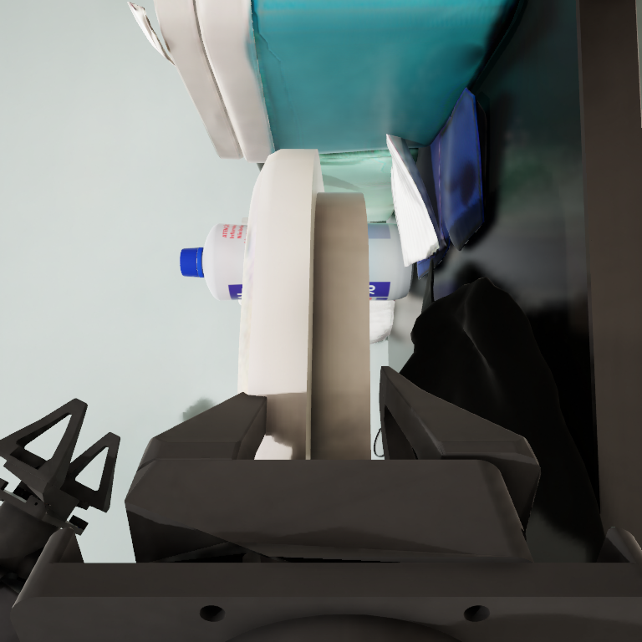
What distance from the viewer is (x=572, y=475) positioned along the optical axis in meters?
0.203

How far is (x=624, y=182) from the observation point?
213 millimetres

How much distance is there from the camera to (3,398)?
2.440 feet

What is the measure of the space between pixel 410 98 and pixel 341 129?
63 millimetres

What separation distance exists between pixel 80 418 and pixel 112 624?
45.4 cm

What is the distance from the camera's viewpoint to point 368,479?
10.0 centimetres

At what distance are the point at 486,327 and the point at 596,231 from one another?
0.188 ft

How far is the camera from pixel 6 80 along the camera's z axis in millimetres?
779

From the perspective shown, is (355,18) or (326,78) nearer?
(355,18)

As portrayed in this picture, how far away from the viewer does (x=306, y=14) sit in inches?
10.28

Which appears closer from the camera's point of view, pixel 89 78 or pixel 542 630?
pixel 542 630

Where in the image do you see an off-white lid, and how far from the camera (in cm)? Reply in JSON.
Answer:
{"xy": [325, 345], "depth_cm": 15.7}

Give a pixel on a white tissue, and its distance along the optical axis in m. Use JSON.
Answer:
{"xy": [425, 226], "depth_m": 0.430}

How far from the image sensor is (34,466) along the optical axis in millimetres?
461

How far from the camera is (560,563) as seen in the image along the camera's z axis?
8.5cm

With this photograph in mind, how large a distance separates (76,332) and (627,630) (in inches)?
30.51

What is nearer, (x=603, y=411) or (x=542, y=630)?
(x=542, y=630)

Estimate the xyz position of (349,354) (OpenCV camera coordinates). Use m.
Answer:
(0.008, 0.010, 0.157)

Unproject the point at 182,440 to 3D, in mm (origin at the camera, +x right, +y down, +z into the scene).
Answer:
(-28, 24, 108)

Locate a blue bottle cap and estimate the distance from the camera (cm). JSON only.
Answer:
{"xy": [191, 257], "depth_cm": 57.2}
